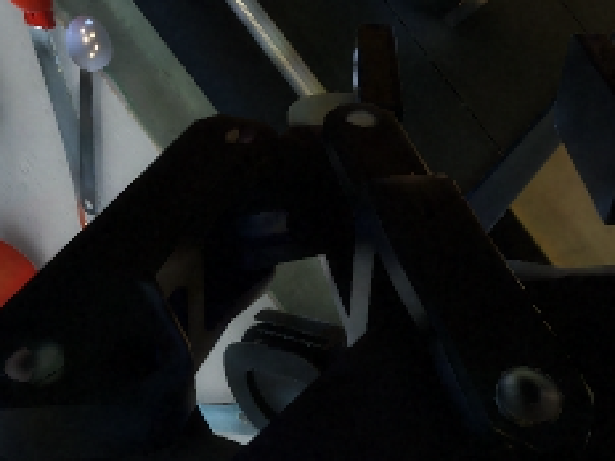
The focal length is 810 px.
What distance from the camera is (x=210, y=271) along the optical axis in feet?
0.419

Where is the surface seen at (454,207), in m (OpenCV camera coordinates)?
(0.018, -0.003, 0.098)

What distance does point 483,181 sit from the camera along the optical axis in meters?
0.440

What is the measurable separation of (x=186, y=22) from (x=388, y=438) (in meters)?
0.317

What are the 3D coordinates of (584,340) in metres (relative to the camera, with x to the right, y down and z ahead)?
(0.030, 0.012, 0.091)

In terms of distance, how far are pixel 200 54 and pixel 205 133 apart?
0.852 feet

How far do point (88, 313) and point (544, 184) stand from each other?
1321 mm

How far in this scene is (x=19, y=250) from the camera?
44.6 cm

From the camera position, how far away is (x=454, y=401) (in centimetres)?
8.0

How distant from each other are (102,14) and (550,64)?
0.310 metres

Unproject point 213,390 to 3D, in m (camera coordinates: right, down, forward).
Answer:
(-0.044, 0.073, 0.393)

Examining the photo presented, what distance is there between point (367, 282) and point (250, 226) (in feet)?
0.081

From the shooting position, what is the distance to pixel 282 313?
0.308m

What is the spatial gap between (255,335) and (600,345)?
25.2 cm

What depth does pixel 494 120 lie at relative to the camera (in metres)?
0.466

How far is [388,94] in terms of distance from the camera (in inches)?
5.30

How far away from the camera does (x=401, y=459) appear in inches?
3.09

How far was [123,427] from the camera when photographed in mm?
82
